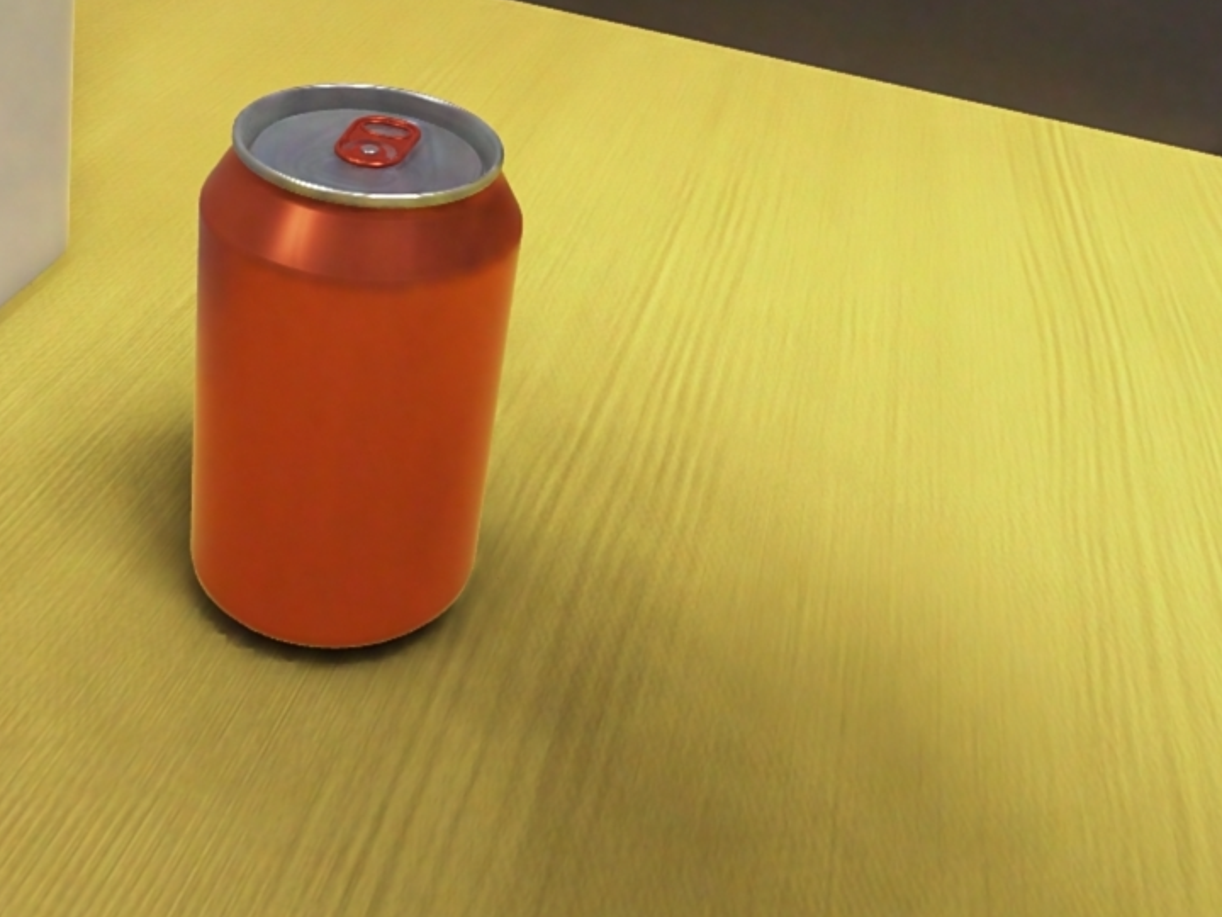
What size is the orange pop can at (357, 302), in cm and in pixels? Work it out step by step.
True size ~ 12.2 cm
Opposite edges: (350, 646), (363, 83)
Size in the image = sqrt((363 - 350)**2 + (646 - 83)**2) = 563 px
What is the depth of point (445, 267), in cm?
26.8
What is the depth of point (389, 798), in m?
0.282
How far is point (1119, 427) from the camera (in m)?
0.453
